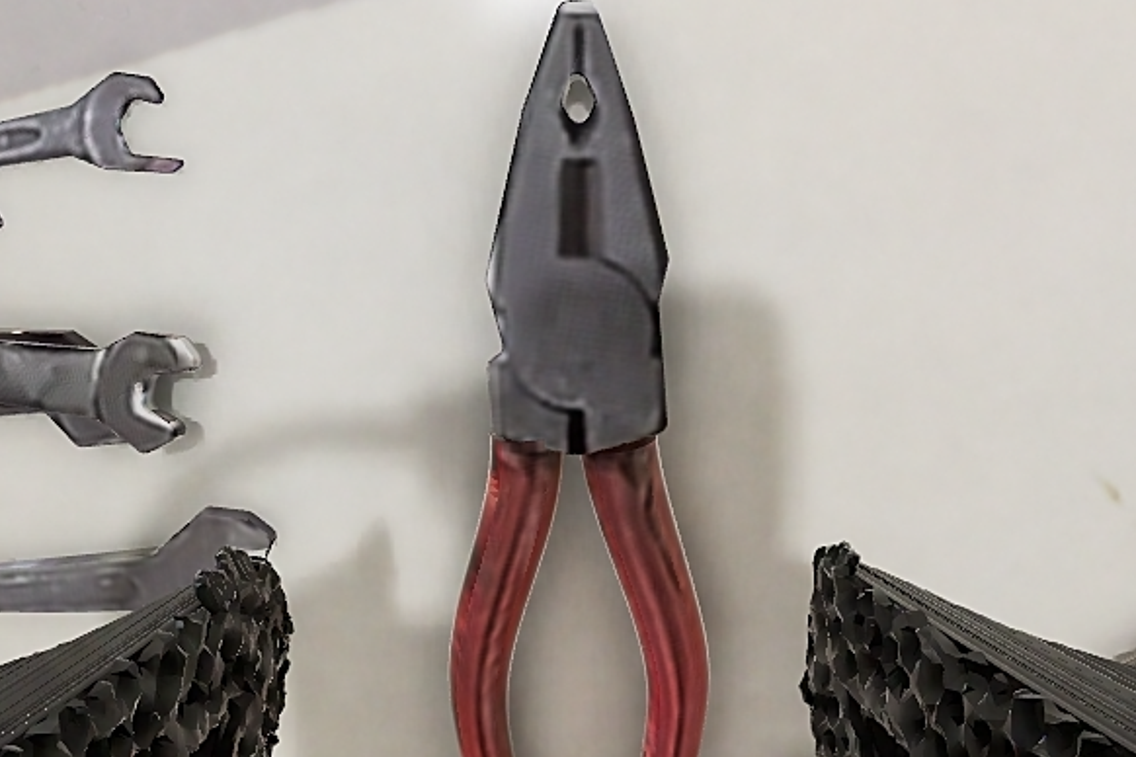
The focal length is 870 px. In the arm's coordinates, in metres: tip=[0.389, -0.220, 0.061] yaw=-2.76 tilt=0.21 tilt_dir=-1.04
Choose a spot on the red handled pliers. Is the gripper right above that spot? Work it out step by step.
Red handled pliers: at (563, 391)
Spot straight below the gripper: (547, 464)
Gap right in the image ~ 0.002 m
Gap up in the image ~ 0.013 m
Image right, in the arm's axes = (cos(yaw), sin(yaw)) = (cos(-2.76), sin(-2.76)) = (-0.928, -0.372)
Image up, in the arm's axes = (-sin(yaw), cos(yaw)) = (0.372, -0.928)
Move = gap right * image right + gap up * image up = 0.002 * (-0.928, -0.372) + 0.013 * (0.372, -0.928) = (0.003, -0.013) m
Target = tip + move = (0.389, -0.220) + (0.003, -0.013) = (0.392, -0.233) m
Length of the move = sqrt(0.003**2 + (-0.013)**2) = 0.013 m
Lined up (within 0.02 m)? 0.013 < 0.02, so yes
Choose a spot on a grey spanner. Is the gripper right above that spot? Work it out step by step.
Grey spanner: at (30, 594)
Spot straight below the gripper: (547, 464)
Gap right in the image ~ -0.119 m
Gap up in the image ~ -0.042 m
Image right, in the arm's axes = (cos(yaw), sin(yaw)) = (cos(-2.76), sin(-2.76)) = (-0.928, -0.372)
Image up, in the arm's axes = (-sin(yaw), cos(yaw)) = (0.372, -0.928)
Move = gap right * image right + gap up * image up = -0.119 * (-0.928, -0.372) + (-0.042) * (0.372, -0.928) = (0.095, 0.083) m
Target = tip + move = (0.389, -0.220) + (0.095, 0.083) = (0.484, -0.137) m
Length of the move = sqrt(0.095**2 + 0.083**2) = 0.126 m
Lined up (within 0.02 m)? 0.126 >= 0.02, so no
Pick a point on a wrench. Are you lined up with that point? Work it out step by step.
Wrench: at (2, 377)
Spot straight below the gripper: (547, 464)
Gap right in the image ~ -0.112 m
Gap up in the image ~ 0.011 m
Image right, in the arm's axes = (cos(yaw), sin(yaw)) = (cos(-2.76), sin(-2.76)) = (-0.928, -0.372)
Image up, in the arm's axes = (-sin(yaw), cos(yaw)) = (0.372, -0.928)
Move = gap right * image right + gap up * image up = -0.112 * (-0.928, -0.372) + 0.011 * (0.372, -0.928) = (0.108, 0.031) m
Target = tip + move = (0.389, -0.220) + (0.108, 0.031) = (0.497, -0.189) m
Length of the move = sqrt(0.108**2 + 0.031**2) = 0.112 m
Lined up (within 0.02 m)? 0.112 >= 0.02, so no
